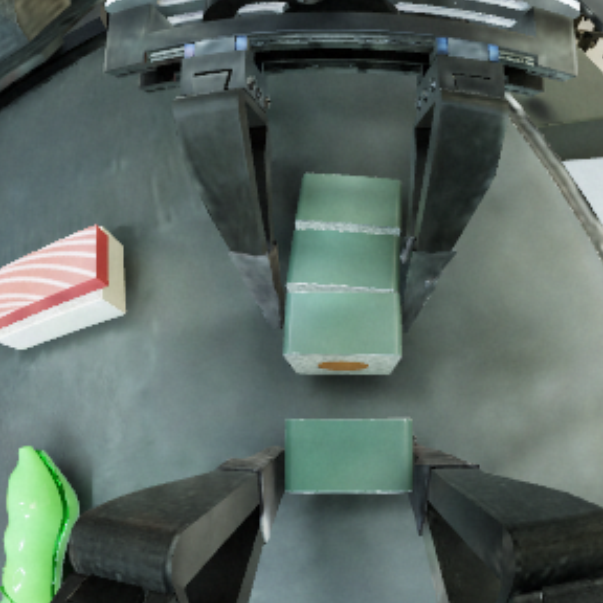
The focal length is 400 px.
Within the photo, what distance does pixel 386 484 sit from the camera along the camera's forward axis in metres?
0.099

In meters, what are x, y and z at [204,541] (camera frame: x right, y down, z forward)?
(-0.018, 0.041, 0.059)

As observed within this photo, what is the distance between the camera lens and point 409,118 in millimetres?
198

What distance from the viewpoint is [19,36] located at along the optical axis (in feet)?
0.735

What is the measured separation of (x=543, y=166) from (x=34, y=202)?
298mm

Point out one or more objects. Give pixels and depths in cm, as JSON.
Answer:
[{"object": "toy salmon slice", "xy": [51, 264], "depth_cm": 15.0}, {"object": "green pea pod", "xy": [26, 585], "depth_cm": 10.6}, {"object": "sushi slice", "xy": [342, 317], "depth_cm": 12.4}, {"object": "green block", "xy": [342, 447], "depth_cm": 10.4}]

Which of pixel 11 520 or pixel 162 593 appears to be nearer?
pixel 162 593

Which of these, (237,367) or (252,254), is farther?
(237,367)

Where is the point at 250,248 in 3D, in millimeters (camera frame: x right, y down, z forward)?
(-16, -16, 120)

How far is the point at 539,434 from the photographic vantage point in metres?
0.138

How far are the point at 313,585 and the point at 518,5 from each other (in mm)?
222

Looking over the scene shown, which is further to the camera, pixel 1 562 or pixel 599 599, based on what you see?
pixel 1 562

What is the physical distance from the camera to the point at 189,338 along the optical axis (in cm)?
16.7

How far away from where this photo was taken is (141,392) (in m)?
0.161

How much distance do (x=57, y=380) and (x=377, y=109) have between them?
0.216m

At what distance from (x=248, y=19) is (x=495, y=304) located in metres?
0.145

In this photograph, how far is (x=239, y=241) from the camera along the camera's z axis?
119 mm

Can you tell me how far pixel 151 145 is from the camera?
0.209 meters
